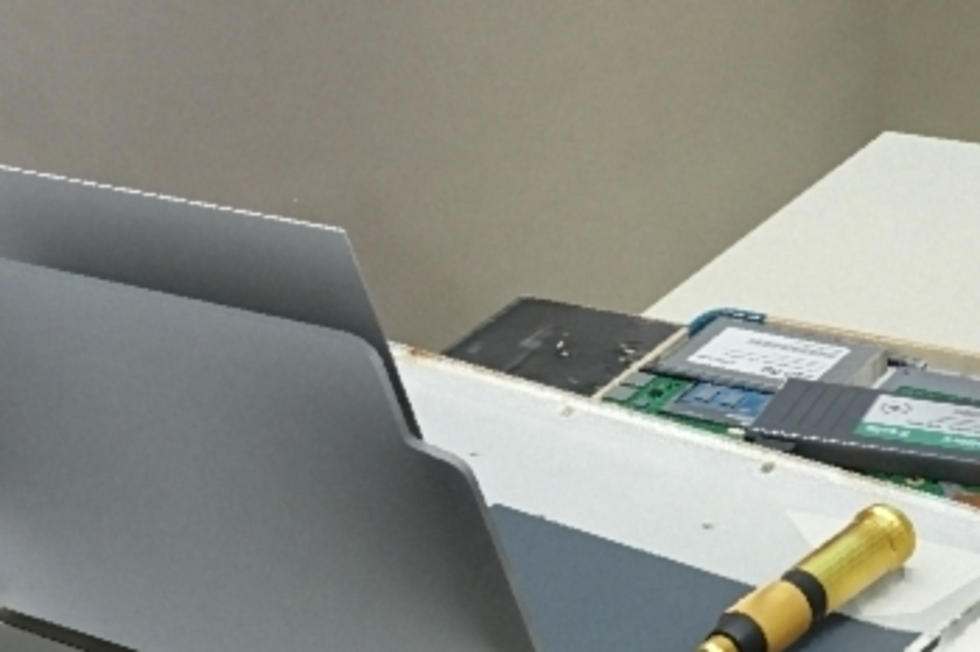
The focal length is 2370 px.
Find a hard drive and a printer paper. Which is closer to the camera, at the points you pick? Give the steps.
Hard drive: pixel (737, 345), depth ≈ 121.9 cm
Printer paper: pixel (264, 278), depth ≈ 60.4 cm
Comparison: 60.4 < 121.9
Answer: printer paper
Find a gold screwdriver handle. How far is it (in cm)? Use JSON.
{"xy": [816, 594], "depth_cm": 77.3}
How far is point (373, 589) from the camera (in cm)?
68.0
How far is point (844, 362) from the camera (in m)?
1.192
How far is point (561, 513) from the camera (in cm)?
86.6
